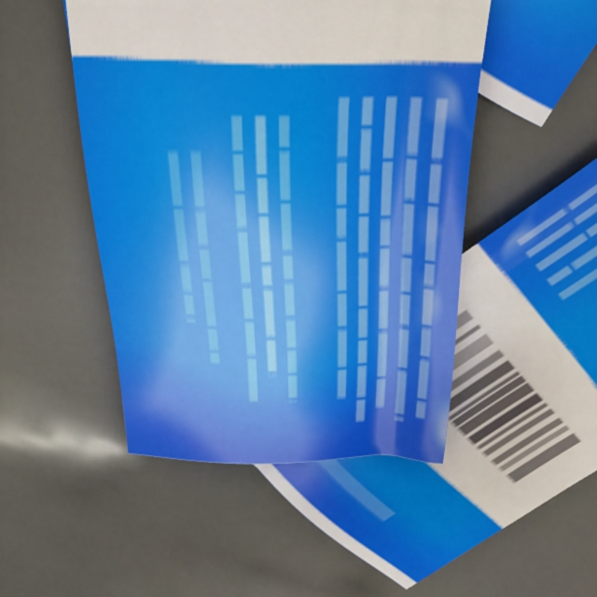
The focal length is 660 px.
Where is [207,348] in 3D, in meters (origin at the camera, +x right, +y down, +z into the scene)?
(-0.015, 0.008, 0.110)

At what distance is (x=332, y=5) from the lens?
88 mm

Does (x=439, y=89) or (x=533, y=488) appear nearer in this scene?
(x=439, y=89)

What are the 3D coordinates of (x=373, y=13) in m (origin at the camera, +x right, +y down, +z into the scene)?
(0.010, -0.038, 0.088)

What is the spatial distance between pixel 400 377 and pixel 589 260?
0.119 ft

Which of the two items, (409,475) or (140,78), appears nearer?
(140,78)

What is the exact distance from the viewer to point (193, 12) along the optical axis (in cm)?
8.8

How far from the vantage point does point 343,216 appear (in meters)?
0.100

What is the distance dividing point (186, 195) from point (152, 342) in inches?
1.04

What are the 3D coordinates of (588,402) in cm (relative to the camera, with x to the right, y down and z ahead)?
(5.2, 1.9, 12.0)

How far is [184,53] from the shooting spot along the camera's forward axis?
0.091 m

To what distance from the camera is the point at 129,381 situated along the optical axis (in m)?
0.114

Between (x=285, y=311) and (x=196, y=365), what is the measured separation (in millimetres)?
18

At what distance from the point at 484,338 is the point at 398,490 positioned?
0.117ft

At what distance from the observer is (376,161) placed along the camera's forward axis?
97 millimetres

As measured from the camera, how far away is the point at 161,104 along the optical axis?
0.094 meters

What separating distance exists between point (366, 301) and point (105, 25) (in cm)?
5.5

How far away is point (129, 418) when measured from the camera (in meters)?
0.117

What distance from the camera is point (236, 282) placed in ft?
0.344

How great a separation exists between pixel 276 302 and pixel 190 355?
0.018 m
